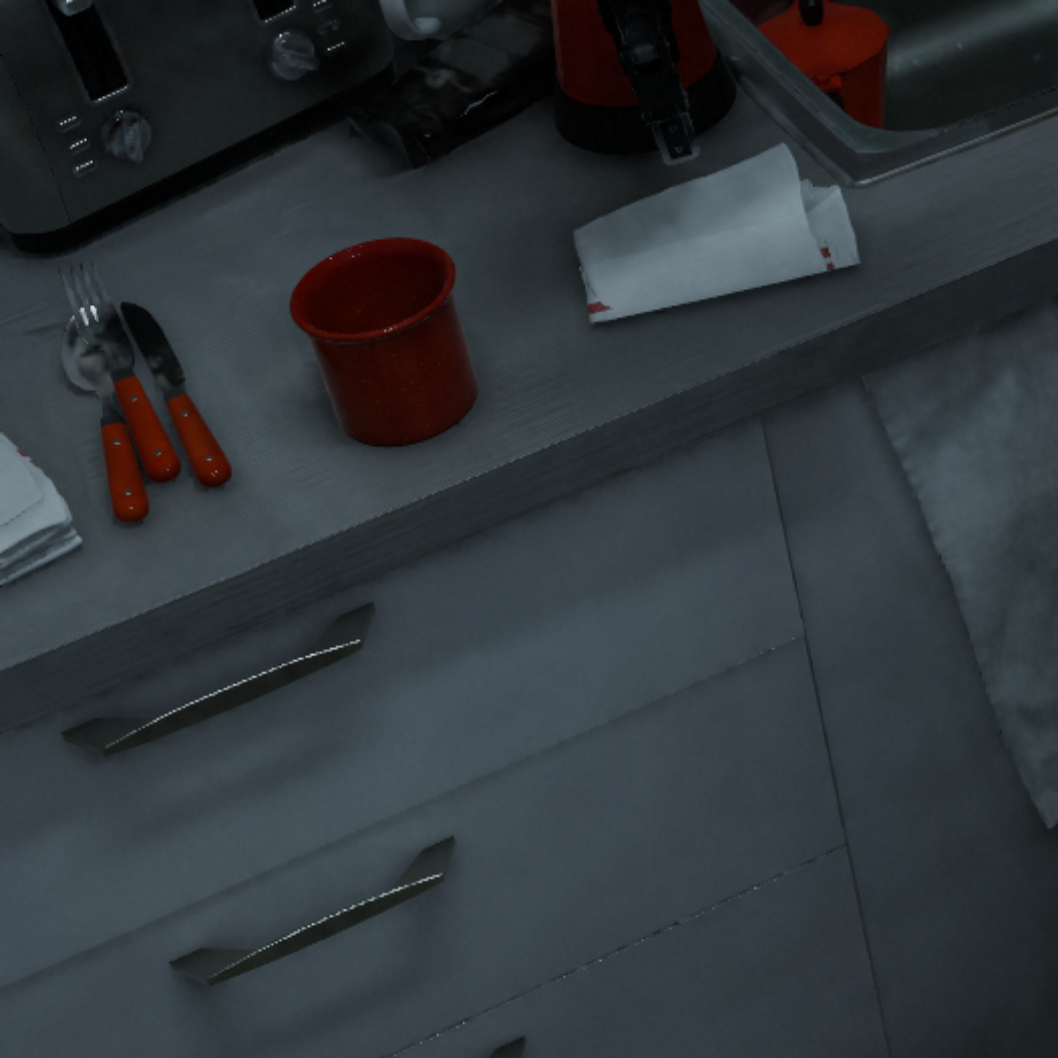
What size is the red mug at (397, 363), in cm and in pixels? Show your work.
True span ≈ 11.5 cm
Endpoints: (358, 245), (423, 440)
Apparent span = sqrt((423 - 358)^2 + (440 - 245)^2) = 206 px
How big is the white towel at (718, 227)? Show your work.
True span ≈ 15.7 cm
Endpoints: (579, 260), (842, 198)
Apparent span = sqrt((842 - 579)^2 + (260 - 198)^2) = 270 px
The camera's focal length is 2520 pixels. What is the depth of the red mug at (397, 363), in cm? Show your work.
Depth = focal length * true span / apparent span = 2520 * 11.5 / 206 = 140.7 cm
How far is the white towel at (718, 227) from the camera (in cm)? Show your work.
Depth = focal length * true span / apparent span = 2520 * 15.7 / 270 = 146.5 cm
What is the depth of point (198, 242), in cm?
156.8
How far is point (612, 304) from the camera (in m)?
1.431
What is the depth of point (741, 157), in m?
1.543
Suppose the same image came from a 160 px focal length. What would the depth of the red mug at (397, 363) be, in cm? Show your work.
Depth = focal length * true span / apparent span = 160 * 11.5 / 206 = 8.9 cm
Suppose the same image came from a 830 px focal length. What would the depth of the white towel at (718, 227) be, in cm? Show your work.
Depth = focal length * true span / apparent span = 830 * 15.7 / 270 = 48.3 cm
